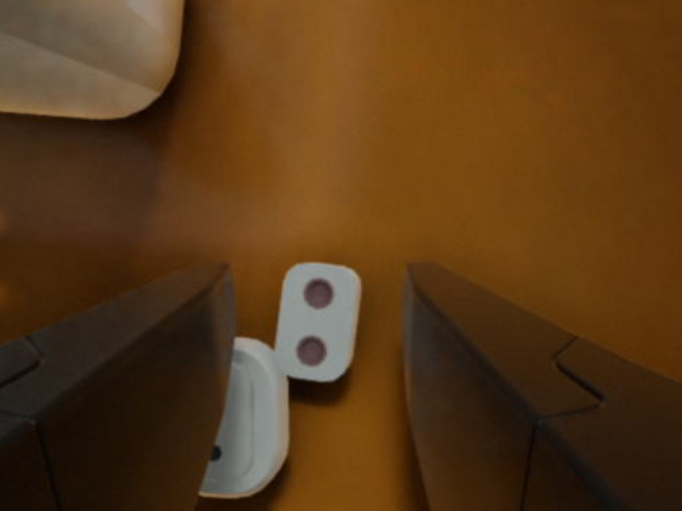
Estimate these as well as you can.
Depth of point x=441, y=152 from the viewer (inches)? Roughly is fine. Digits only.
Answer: 5
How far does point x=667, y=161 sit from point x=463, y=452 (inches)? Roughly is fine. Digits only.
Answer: 3
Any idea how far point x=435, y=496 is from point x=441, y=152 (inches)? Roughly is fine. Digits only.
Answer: 2
